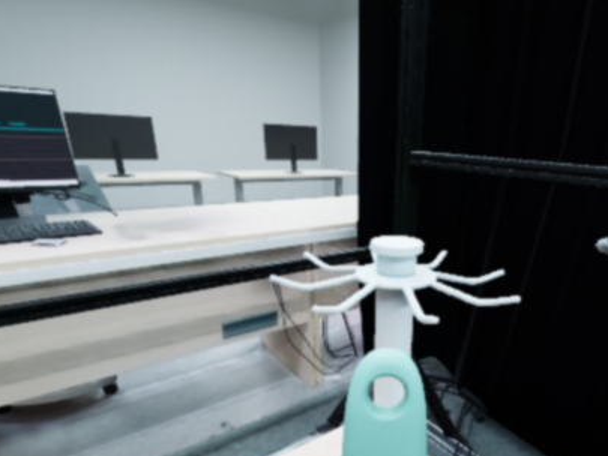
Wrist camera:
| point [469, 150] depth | 163.4 centimeters |
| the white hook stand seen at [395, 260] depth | 18.3 centimeters |
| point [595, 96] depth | 116.2 centimeters |
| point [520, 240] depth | 138.2 centimeters |
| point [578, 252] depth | 116.1 centimeters |
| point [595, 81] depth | 115.7 centimeters |
